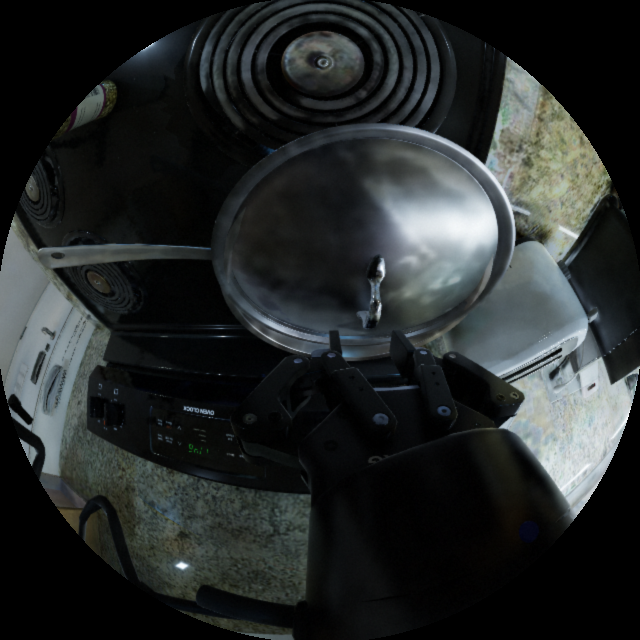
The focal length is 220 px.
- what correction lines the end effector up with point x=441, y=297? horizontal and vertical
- Right by 104 millimeters; up by 19 millimeters.
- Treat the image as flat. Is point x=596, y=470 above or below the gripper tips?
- Below.
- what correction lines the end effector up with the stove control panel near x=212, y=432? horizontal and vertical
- Left by 211 millimeters; down by 202 millimeters.
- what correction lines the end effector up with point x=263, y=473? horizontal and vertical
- Left by 123 millimeters; down by 246 millimeters.
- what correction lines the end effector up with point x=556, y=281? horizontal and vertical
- Right by 318 millimeters; up by 62 millimeters.
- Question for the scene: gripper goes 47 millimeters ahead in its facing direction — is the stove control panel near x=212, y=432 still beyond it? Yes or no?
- Yes.
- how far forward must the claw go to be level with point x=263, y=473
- 25 millimeters.
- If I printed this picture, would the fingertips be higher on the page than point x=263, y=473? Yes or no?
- Yes.
